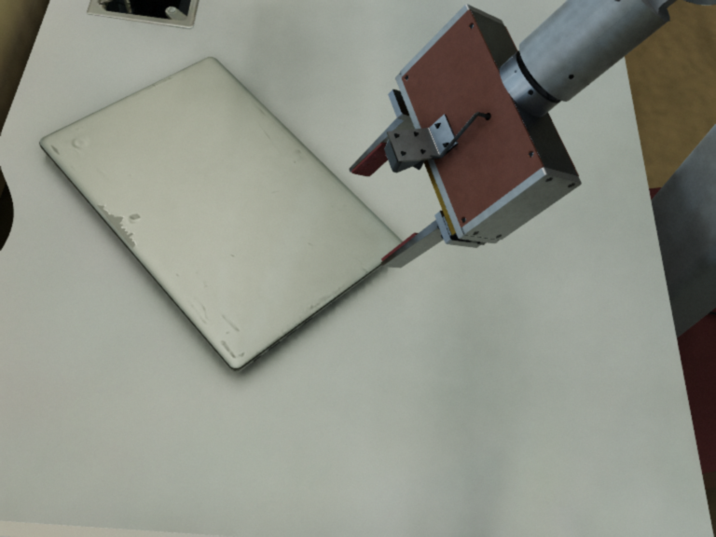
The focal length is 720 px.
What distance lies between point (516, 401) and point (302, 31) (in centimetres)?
57.7

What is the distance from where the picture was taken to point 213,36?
0.971 meters

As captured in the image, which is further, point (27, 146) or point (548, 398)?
point (27, 146)

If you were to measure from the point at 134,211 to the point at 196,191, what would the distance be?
0.071 m

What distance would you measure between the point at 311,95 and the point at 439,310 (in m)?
0.339

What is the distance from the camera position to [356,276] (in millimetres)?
797

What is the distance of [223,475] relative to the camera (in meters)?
0.692

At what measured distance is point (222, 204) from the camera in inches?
32.15

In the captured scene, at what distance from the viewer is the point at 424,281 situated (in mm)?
828

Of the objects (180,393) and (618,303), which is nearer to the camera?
(180,393)

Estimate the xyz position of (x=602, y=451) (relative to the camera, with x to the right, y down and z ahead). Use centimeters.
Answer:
(25.6, 19.1, 75.5)

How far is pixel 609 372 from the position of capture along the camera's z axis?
2.630ft

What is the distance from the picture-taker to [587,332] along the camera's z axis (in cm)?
82.3

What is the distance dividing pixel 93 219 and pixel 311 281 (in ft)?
0.842

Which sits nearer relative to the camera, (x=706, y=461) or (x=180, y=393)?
(x=180, y=393)

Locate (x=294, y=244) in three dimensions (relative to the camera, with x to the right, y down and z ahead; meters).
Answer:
(-0.071, -0.026, 0.804)

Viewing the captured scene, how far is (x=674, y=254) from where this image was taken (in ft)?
3.412

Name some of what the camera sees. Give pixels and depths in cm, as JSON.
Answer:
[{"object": "silver closed laptop", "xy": [238, 191], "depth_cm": 82.9}]
